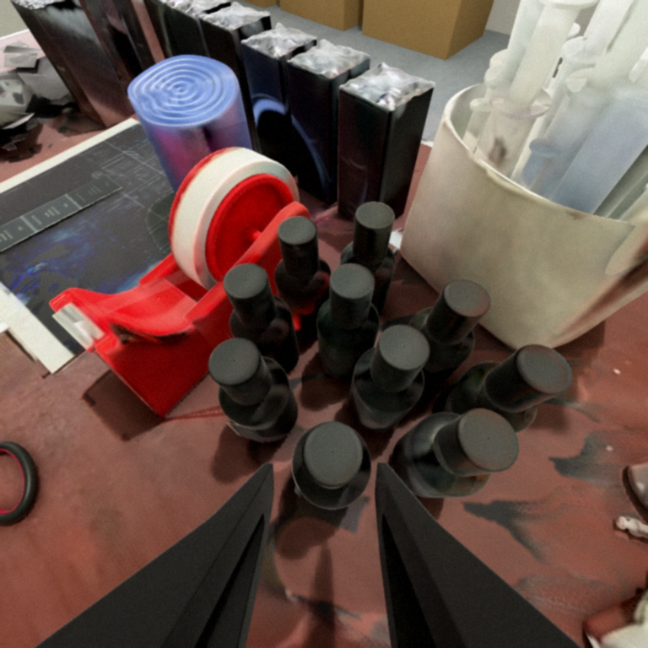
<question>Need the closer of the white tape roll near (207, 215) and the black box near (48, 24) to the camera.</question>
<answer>The white tape roll</answer>
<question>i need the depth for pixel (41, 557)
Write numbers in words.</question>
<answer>One hundred sixty millimetres</answer>
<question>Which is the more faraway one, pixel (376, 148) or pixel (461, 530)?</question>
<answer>Pixel (376, 148)</answer>
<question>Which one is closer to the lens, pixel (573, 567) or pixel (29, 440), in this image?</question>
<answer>Pixel (573, 567)</answer>
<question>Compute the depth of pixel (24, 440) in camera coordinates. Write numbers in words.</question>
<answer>One hundred ninety millimetres</answer>
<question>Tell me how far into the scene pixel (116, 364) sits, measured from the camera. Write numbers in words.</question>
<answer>One hundred forty-one millimetres</answer>
